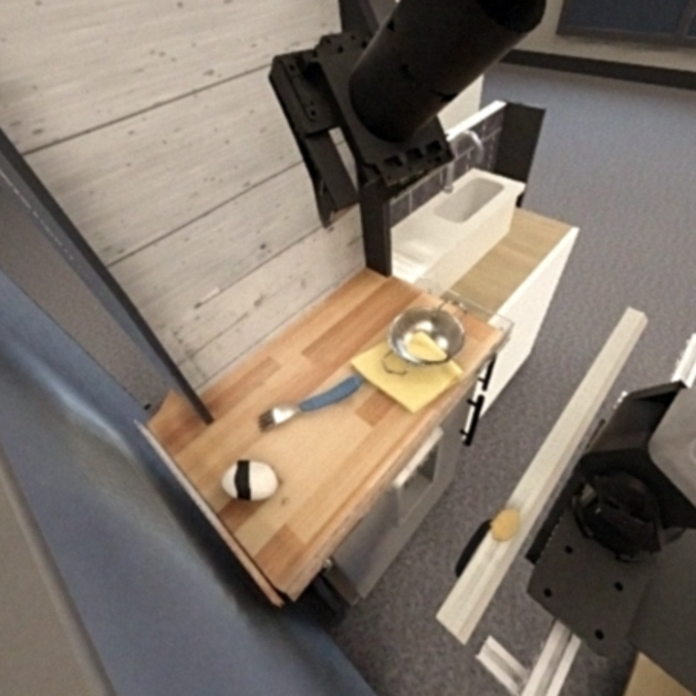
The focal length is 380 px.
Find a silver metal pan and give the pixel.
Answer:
(426, 321)

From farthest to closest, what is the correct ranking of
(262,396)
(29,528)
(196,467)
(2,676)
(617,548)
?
(262,396) → (196,467) → (617,548) → (29,528) → (2,676)

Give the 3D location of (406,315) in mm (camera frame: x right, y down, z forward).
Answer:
(83, -47, 499)

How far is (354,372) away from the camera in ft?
1.619

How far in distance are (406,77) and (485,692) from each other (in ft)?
3.240

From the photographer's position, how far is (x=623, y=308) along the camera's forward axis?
124.9 centimetres

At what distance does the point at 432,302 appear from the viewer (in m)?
0.553

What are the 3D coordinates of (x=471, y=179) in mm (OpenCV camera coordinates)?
(264, -354, 754)

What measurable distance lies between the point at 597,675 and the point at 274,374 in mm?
848

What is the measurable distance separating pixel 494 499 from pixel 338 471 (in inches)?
27.06

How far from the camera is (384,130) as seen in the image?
23.8 cm

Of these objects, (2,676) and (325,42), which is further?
(325,42)

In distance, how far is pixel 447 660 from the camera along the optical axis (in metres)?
0.773

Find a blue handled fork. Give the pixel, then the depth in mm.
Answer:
(285, 413), 456 mm

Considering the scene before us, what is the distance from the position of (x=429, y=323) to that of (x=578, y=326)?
986 mm

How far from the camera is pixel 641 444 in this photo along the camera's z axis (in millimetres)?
218

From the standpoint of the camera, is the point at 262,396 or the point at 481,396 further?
the point at 481,396

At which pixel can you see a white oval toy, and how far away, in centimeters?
[251, 487], 39.0 centimeters

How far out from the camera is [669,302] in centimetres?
124.0

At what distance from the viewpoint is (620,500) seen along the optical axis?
250 mm
